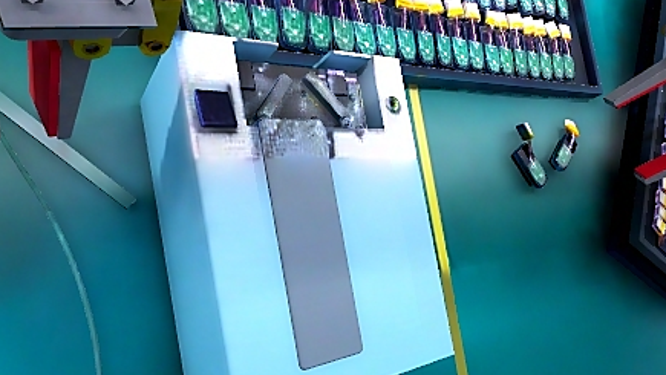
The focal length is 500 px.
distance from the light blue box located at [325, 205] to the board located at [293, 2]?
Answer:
roughly 7.0 in
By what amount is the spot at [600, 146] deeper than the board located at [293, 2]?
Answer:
roughly 7.6 in
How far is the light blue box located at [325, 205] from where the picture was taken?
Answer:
roughly 10.3 in
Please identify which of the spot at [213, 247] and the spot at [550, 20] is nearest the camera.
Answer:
the spot at [213, 247]
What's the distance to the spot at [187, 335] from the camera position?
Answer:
roughly 11.0 in
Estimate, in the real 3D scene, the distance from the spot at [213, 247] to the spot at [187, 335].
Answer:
roughly 3.0 in
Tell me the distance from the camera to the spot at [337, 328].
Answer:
roughly 9.7 in
